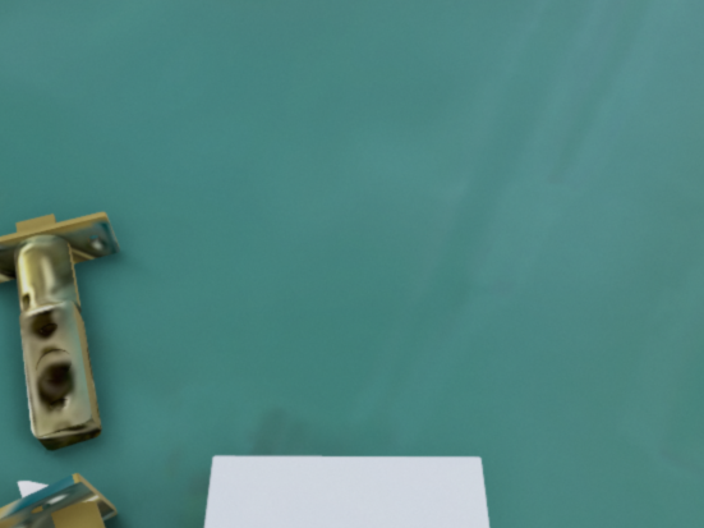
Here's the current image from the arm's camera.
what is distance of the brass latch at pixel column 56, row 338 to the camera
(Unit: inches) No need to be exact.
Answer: Roughly 10 in from the viewpoint.
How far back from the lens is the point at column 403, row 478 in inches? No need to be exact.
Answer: That's 7 in.
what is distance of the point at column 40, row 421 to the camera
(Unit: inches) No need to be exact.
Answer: 10 in or so.
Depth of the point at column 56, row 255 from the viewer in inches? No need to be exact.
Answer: Approximately 11 in.
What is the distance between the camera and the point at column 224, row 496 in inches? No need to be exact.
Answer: About 7 in.
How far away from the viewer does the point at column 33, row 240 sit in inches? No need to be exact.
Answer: Roughly 11 in from the viewpoint.
